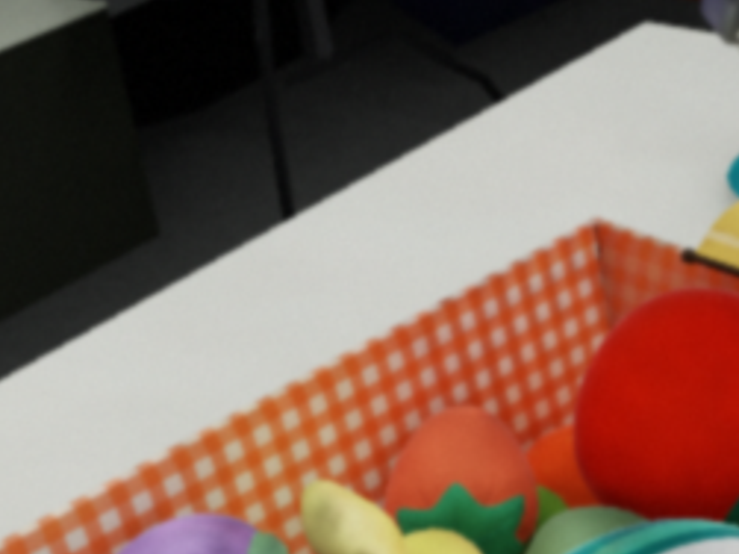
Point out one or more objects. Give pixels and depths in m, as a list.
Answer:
- red toy fruit [666, 437]: 0.461 m

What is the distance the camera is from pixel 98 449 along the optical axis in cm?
67.1

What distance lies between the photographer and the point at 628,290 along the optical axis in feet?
1.847

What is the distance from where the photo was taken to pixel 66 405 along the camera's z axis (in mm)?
706

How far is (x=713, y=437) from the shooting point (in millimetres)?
457

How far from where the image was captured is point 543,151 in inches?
34.11

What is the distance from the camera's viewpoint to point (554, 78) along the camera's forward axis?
95.6cm

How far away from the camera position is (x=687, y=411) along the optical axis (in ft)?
1.507
